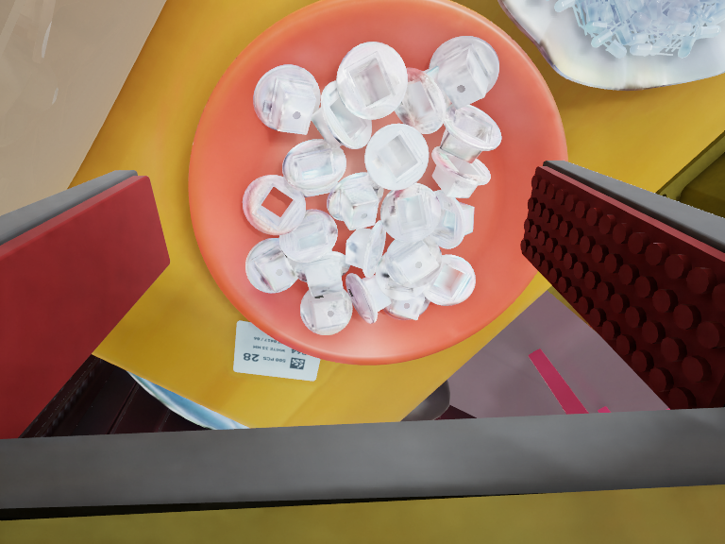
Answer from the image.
The z-distance from the camera to the spot at pixel x=144, y=272 is 0.086 meters.
A straight line from the spot at pixel x=217, y=95 to the clear plastic cap @ x=463, y=64 would be 0.111 meters long.
Comparing how far the spot at pixel x=333, y=194 and the clear plastic cap @ x=463, y=64 are from the camera, the farther is the spot at pixel x=333, y=194.
The image puts the spot at pixel x=702, y=180 at a depth of 0.464 meters.
The camera's distance to the spot at pixel x=217, y=95 comes out to 0.185 meters.
